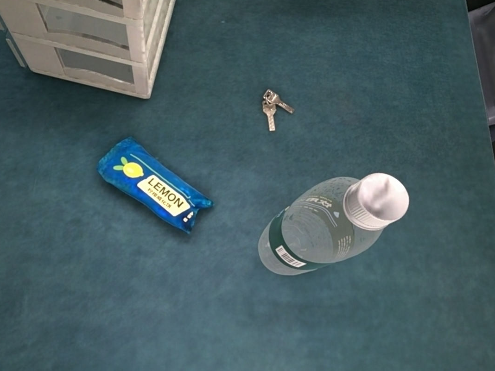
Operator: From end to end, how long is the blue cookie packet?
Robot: 12.3cm
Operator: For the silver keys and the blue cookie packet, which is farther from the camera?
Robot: The silver keys
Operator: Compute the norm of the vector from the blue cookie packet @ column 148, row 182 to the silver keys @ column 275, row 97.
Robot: 20.2cm
